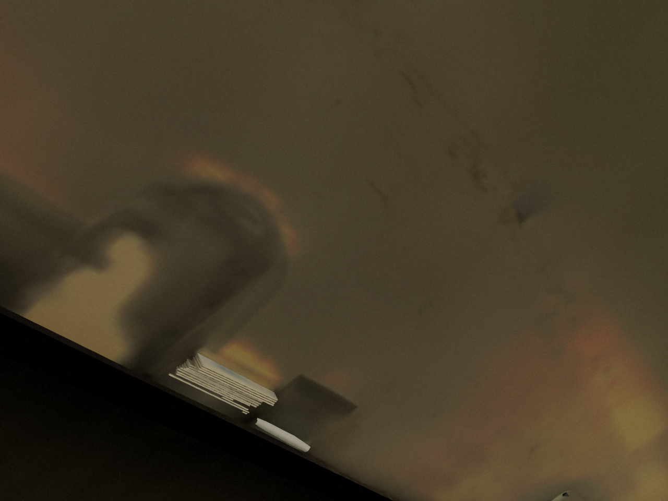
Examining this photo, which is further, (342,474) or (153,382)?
(342,474)

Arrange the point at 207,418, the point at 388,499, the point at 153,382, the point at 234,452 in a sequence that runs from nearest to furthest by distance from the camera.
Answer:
the point at 153,382 → the point at 207,418 → the point at 234,452 → the point at 388,499

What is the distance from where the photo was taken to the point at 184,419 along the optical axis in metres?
0.790

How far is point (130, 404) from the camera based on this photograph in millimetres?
746

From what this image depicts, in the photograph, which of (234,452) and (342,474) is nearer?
(234,452)

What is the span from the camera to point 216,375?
76.3 centimetres

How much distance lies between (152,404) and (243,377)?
0.083 meters

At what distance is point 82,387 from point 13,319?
0.098 m

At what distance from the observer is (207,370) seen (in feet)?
2.462

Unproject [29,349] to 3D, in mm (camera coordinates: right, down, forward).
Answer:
(-215, 70, 657)

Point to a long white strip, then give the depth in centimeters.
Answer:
(283,433), 88.8 centimeters

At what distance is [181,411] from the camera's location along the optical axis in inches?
30.77

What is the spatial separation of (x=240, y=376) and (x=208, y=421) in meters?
0.052

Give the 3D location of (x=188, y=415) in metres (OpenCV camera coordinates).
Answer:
(-0.123, 0.139, 0.789)

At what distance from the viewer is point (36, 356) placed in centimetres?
66.5

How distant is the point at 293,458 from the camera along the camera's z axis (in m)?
0.910

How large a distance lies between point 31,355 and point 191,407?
0.539 ft

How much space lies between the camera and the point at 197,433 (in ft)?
2.664
